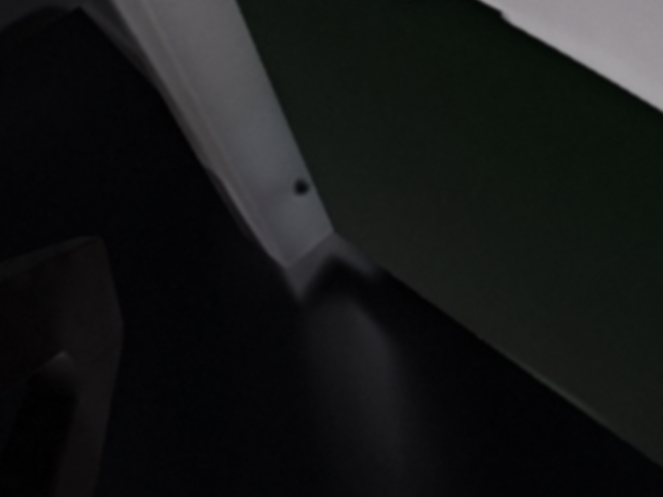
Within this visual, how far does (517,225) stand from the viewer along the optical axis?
0.321 m

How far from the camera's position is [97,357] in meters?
0.082

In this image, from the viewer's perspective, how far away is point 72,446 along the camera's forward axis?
0.075 meters

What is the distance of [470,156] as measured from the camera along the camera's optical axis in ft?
1.000

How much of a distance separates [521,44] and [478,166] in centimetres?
8.9

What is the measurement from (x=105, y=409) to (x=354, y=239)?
0.443 m

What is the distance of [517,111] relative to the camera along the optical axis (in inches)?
9.96

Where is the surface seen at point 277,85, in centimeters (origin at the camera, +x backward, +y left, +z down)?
(-40.5, 3.0, -8.7)

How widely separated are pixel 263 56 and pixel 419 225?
0.123 meters

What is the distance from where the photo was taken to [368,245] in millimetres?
511

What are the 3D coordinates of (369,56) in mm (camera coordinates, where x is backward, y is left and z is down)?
(-302, -15, -77)

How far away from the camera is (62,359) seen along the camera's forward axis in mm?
76

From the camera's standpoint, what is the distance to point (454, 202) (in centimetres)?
35.1

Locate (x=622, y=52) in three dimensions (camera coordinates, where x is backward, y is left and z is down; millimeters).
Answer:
(-140, -57, -39)

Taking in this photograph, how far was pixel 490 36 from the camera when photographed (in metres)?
0.231
